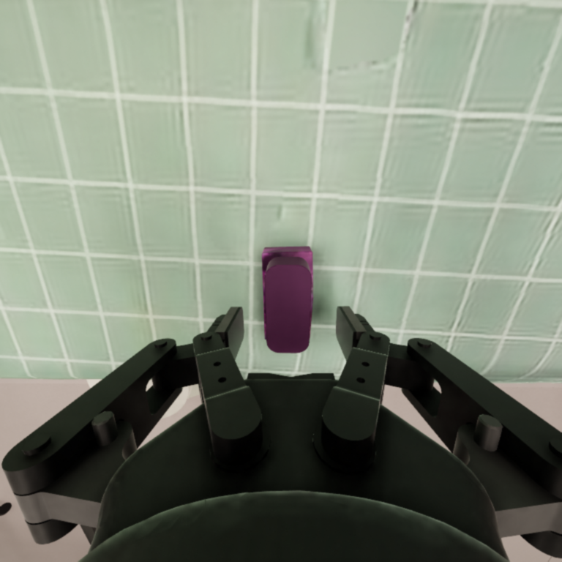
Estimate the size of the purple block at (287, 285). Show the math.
Physical size ≈ 6.7 cm
Opposite edges: (287, 246), (287, 353)
Size in pixels = 353 - 246 = 107 px
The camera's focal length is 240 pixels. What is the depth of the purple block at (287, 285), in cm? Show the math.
Depth = focal length × physical size / size in pixels = 240 × 6.7 / 107 = 15.0 cm
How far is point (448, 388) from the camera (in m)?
0.080
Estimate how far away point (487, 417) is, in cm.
6.4
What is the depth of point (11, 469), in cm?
5.3
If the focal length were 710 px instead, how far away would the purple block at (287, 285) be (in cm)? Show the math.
Depth = focal length × physical size / size in pixels = 710 × 6.7 / 107 = 44.5 cm
